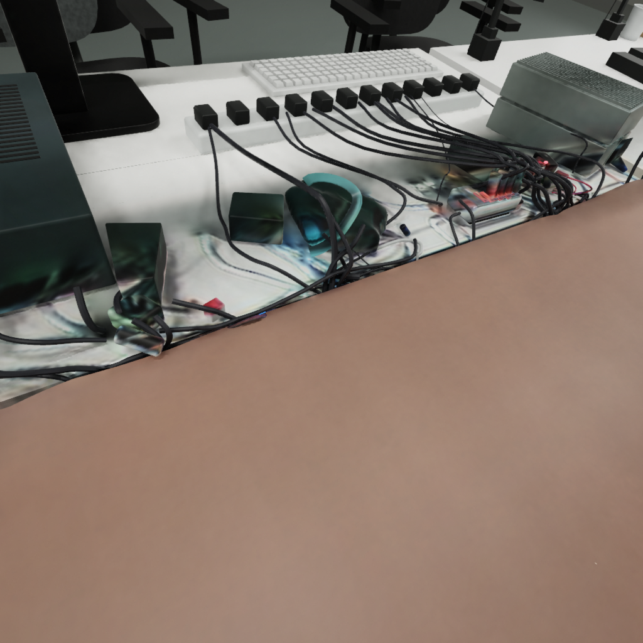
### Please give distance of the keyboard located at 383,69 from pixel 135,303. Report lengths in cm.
76.1 cm

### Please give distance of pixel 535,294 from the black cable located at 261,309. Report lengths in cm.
31.8 cm

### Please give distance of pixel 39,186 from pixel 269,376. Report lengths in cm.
26.5 cm

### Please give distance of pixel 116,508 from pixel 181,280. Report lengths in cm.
22.8 cm

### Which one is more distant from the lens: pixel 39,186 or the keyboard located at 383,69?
The keyboard located at 383,69

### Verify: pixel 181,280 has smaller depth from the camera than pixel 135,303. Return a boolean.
False

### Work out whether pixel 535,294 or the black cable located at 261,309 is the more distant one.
Pixel 535,294

